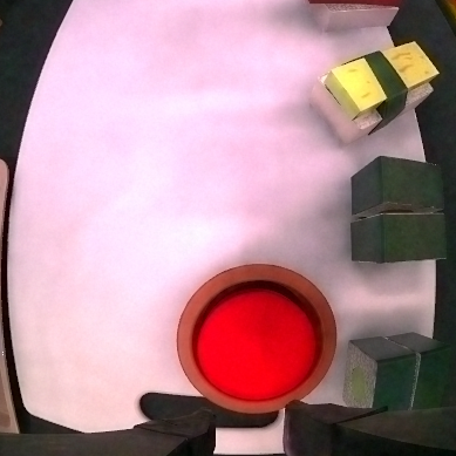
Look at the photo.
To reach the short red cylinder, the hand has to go right.
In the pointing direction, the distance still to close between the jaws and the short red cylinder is 4.1 centimetres.
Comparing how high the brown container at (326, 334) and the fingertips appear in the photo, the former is higher.
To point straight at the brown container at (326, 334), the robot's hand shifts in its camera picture up.
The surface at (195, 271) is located 8.4 centimetres from the end effector's fingertips.
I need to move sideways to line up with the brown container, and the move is 3.4 centimetres right.
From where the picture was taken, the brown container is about 10.4 centimetres away.
